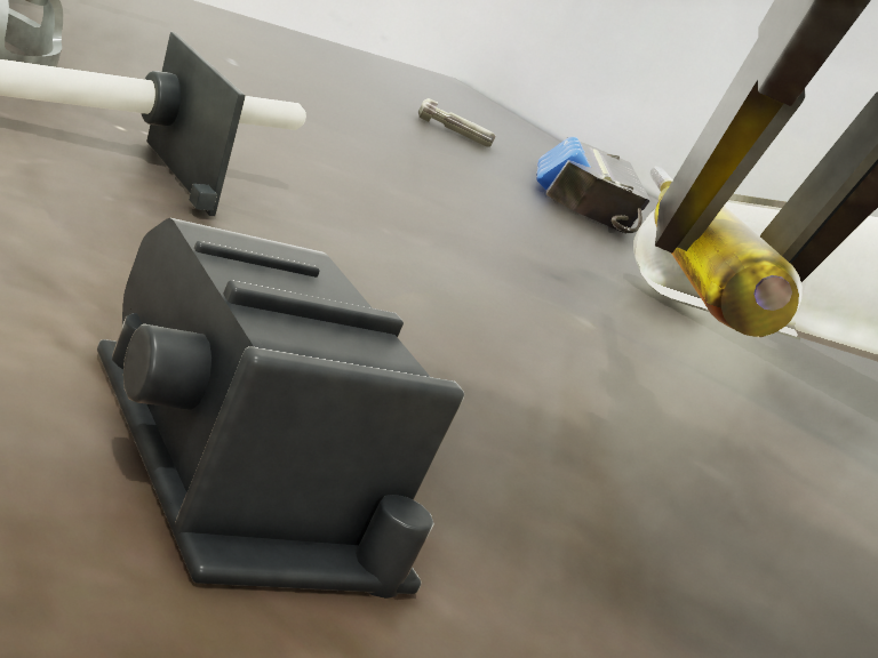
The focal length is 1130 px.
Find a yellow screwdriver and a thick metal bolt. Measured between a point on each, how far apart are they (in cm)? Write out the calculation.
Yellow screwdriver: pixel (761, 303), depth ≈ 20.9 cm
Thick metal bolt: pixel (448, 122), depth ≈ 54.4 cm
Offset across the image ≈ 9.7 cm
Depth offset = 54.4 - 20.9 = 33.5 cm
Total distance = sqrt(offset across the image^2 + depth offset^2) = sqrt(9.7^2 + 33.5^2) = 34.9 cm
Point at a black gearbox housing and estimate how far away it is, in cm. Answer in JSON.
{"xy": [260, 408], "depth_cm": 15.5}
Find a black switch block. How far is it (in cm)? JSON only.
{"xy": [619, 191], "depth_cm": 48.1}
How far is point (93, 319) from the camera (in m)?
0.217
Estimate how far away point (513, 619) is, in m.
0.179
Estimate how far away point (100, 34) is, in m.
0.443
